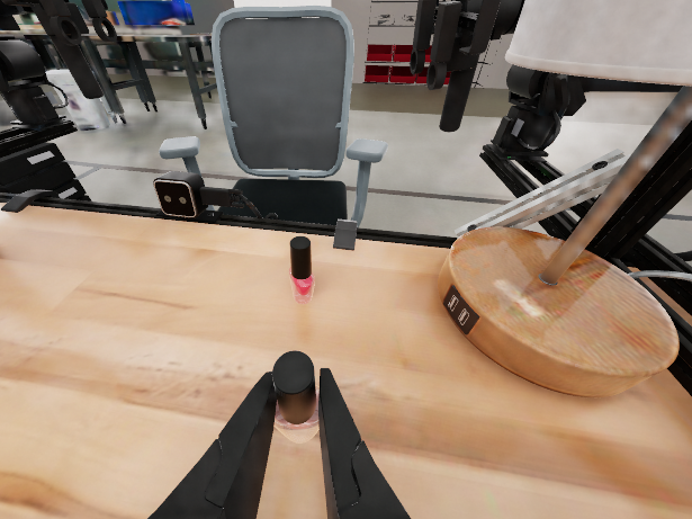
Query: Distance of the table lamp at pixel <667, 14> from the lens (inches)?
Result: Roughly 3.1in.
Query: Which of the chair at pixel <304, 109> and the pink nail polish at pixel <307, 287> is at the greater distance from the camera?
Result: The chair.
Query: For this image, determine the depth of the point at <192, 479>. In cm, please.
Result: Roughly 6.6cm.
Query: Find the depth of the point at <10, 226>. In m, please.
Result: Roughly 0.246m.
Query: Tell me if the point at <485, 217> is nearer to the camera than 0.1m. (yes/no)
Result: No.
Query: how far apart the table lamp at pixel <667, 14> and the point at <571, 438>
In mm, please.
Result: Roughly 198mm.
